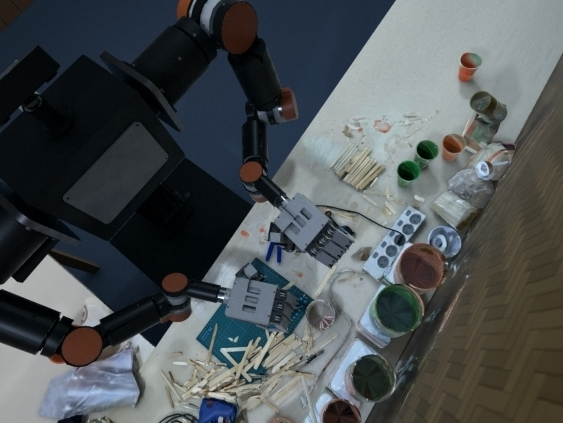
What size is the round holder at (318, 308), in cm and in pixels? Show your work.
Real size ≈ 8.4 cm
Edges: (309, 304), (331, 325)
Size in the image = sqrt((331 - 309)^2 + (325 - 304)^2) = 30 px
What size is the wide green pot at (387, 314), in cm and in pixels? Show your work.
Real size ≈ 10.8 cm
Edges: (378, 293), (413, 329)
Size in the image = sqrt((413 - 378)^2 + (329 - 293)^2) = 50 px
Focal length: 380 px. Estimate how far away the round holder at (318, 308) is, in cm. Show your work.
Depth = focal length * real size / size in the image = 380 * 8.4 / 30 = 106.4 cm
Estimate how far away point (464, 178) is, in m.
1.132
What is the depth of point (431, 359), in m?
0.737
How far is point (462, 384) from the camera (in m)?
0.514
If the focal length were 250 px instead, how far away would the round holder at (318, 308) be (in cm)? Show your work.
Depth = focal length * real size / size in the image = 250 * 8.4 / 30 = 70.0 cm
